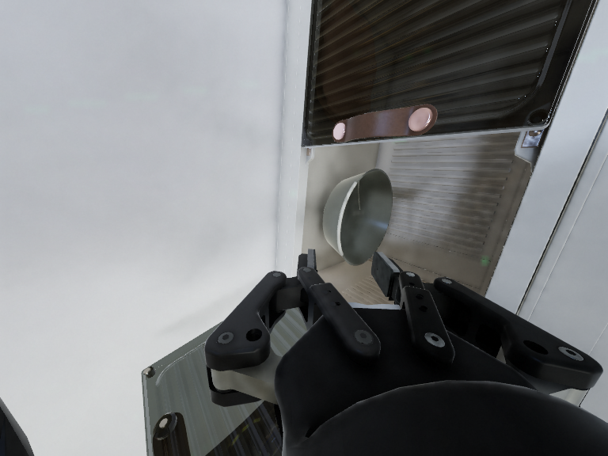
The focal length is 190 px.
The spot at [391, 329] nearer to the lens than the bowl at [355, 209]?
Answer:
yes
How far away from the viewer does the spot at [602, 24] sit? Reply in plain English.
Answer:
Relative to the camera, the spot at [602, 24] sits at a depth of 8.6 cm.
Which of the spot at [442, 165] and the spot at [508, 367] is at the front, depth-wise? Reply in plain English.
Answer:
Out of the spot at [442, 165] and the spot at [508, 367], closest to the camera is the spot at [508, 367].
Can you tell how far the spot at [600, 47] is from the camera? Reply in plain English.
Answer:
The estimated depth of the spot at [600, 47] from the camera is 8.7 cm.
Estimate how far the spot at [356, 126] lies from the bowl at [355, 209] in the physical scene. Reply in plain English.
Answer:
The segment joining the bowl at [355, 209] and the spot at [356, 126] has a length of 25.9 cm.
distance from the spot at [508, 367] to the spot at [391, 329]? Reply in plain English.
Answer:
Measured in 3D, the distance from the spot at [508, 367] to the spot at [391, 329] is 3.6 cm.
